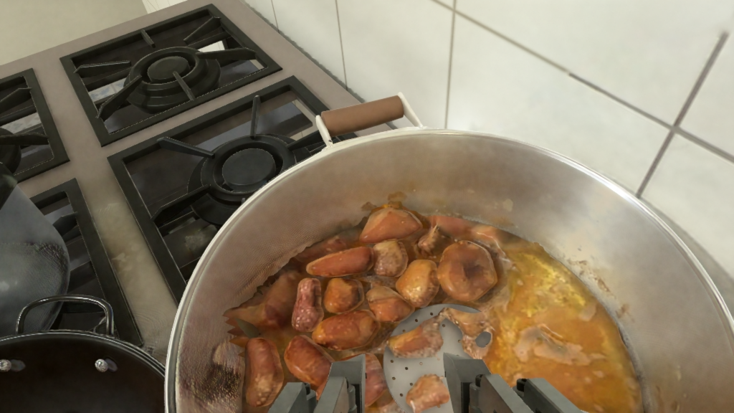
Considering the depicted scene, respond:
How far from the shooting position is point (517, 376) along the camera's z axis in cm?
36.7

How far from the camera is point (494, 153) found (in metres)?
0.442

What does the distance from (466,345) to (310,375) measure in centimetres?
13.4

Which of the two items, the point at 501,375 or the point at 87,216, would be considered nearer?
the point at 501,375

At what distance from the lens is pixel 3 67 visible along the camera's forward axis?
2.876 ft

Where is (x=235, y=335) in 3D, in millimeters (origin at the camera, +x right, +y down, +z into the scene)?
(-112, 110, 404)

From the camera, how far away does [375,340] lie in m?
0.424

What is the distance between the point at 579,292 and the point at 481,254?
0.312 feet

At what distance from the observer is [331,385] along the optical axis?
0.471ft

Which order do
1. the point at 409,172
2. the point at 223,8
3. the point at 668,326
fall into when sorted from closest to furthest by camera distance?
the point at 668,326 → the point at 409,172 → the point at 223,8

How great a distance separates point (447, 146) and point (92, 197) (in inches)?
19.17

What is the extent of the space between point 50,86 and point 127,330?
553 millimetres

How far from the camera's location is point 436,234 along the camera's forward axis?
0.468 metres

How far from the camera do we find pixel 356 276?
46.9 centimetres

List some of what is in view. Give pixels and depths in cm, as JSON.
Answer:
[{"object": "black burner grate", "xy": [116, 159], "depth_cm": 66.9}]

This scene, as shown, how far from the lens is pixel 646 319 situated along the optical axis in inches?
14.94

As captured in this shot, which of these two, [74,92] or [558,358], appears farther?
[74,92]

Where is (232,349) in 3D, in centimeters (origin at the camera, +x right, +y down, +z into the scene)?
(-11.2, 12.0, 39.7)
